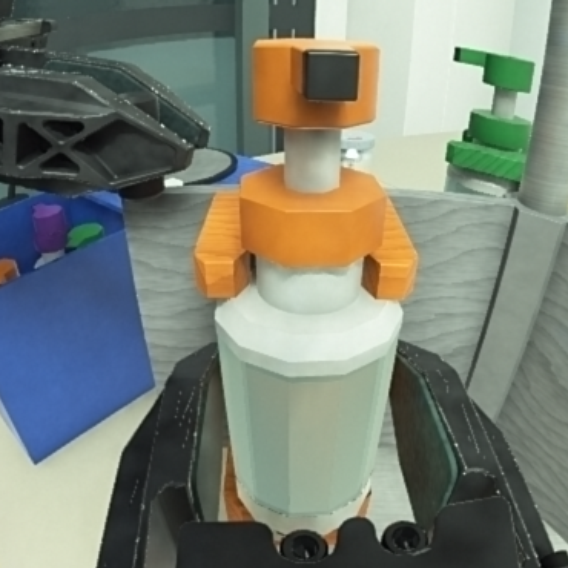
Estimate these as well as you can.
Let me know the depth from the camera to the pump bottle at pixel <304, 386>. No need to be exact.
0.09 m
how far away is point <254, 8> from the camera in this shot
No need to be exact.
1.05 m
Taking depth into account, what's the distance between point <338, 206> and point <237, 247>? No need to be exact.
0.03 m
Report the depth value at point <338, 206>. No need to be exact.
0.08 m
